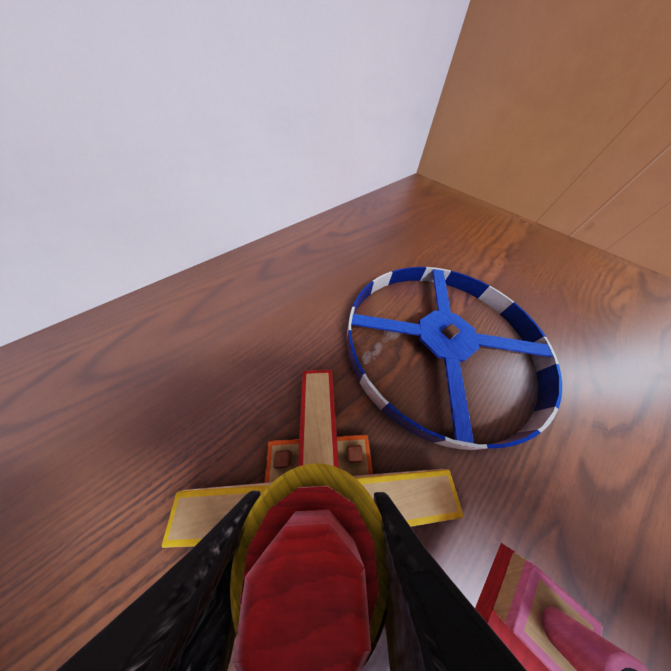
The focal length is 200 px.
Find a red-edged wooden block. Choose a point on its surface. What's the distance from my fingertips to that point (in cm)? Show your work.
Where the fingertips would meet: pixel (317, 503), depth ≈ 9.0 cm
Red-edged wooden block: pixel (318, 433), depth ≈ 17.1 cm
Forward = object depth - fingertip depth = 17.1 - 9.0 = 8.1 cm
Right of the fingertips ≈ -0.6 cm
Down from the fingertips ≈ 0.8 cm
Distance = √(forward² + right² + down²) = √(8.1² + (-0.6)² + 0.8²) = 8.2 cm
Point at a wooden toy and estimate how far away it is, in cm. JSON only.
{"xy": [291, 565], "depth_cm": 4.2}
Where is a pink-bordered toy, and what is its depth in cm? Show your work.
Position in the image: (550, 609)
Edge pixels: (537, 657), (584, 608)
Apparent size = √((584 - 537)² + (657 - 608)²) = 68 px
Actual size ≈ 3.3 cm
Distance from the camera = focal length · actual size / apparent size = 200 · 3.3 / 68 = 9.7 cm
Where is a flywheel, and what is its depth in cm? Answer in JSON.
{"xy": [459, 340], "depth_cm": 24.7}
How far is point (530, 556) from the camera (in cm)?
16.7
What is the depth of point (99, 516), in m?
0.17
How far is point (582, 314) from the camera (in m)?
0.31
